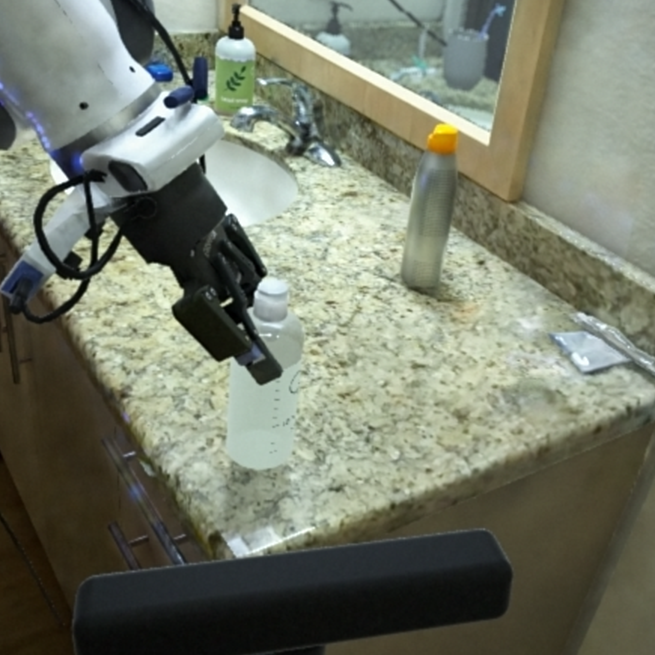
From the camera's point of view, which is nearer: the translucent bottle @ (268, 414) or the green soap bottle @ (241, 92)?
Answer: the translucent bottle
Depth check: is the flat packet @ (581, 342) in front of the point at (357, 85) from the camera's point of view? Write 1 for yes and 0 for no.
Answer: 1
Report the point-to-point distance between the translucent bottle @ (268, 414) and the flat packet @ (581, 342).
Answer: around 43.7 cm
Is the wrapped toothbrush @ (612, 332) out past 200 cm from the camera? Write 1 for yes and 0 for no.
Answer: 0
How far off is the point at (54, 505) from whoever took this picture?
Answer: around 139.3 cm
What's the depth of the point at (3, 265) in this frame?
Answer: around 117.9 cm
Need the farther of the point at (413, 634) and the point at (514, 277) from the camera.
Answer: the point at (514, 277)
